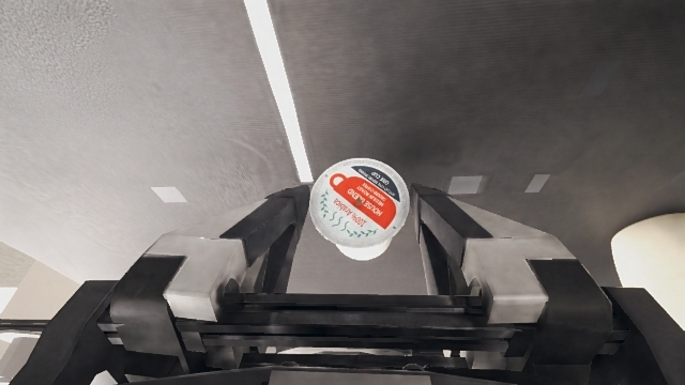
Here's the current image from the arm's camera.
Query: I want to know how far the white coffee capsule at (350, 188) is from the camera. Report lengths in metres.
Result: I'd say 0.166 meters.
Query: What's the depth of the spot at (499, 336) in this frame, in metres?
Result: Estimated at 0.078 meters.
Query: Let me know the depth of the spot at (152, 365). Report lengths in metres.
Result: It's about 0.085 meters away.
Query: Is the spot at (302, 212) less than 0.2 meters out from the lens?
Result: Yes
Query: Checking: how far is the spot at (476, 186) from my camera right now, in metres?
Result: It's 0.226 meters away.
